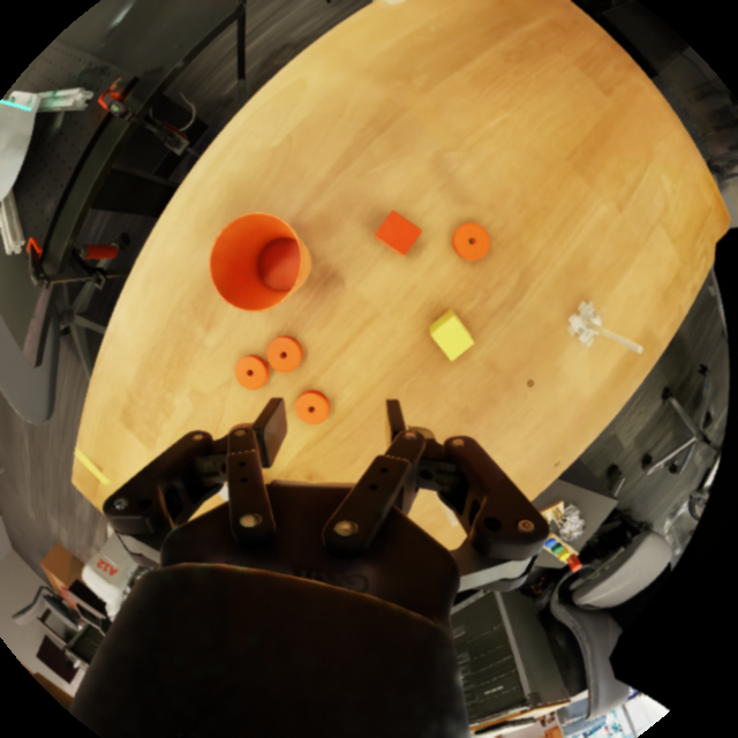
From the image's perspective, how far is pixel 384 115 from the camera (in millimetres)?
245

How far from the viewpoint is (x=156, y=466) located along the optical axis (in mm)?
94

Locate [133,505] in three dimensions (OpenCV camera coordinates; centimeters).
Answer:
(-7.5, 4.3, 7.3)

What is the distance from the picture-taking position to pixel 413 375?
1.065 feet

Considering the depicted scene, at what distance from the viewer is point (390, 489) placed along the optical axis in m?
0.086

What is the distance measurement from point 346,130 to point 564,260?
0.875 ft

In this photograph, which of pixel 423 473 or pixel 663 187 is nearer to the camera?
pixel 423 473

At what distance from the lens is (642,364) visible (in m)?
0.317

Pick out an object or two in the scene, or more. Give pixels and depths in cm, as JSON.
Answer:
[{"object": "white post", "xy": [589, 323], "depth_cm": 29.2}, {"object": "red toy cube", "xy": [392, 234], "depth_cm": 25.3}, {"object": "yellow toy block", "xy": [447, 334], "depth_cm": 28.3}, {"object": "orange disc", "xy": [251, 383], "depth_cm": 31.9}, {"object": "orange cup", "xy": [255, 264], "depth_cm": 28.5}]

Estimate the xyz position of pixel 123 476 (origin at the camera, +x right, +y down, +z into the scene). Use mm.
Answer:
(-399, 176, 381)

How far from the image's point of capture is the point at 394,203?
0.274 meters

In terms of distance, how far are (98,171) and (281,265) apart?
0.921 ft

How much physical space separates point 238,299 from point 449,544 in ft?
1.377

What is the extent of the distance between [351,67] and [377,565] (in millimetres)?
402

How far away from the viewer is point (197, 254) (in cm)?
28.7

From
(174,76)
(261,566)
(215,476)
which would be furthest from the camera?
(174,76)

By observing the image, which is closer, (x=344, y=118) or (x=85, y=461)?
(x=344, y=118)

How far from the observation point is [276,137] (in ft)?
0.825
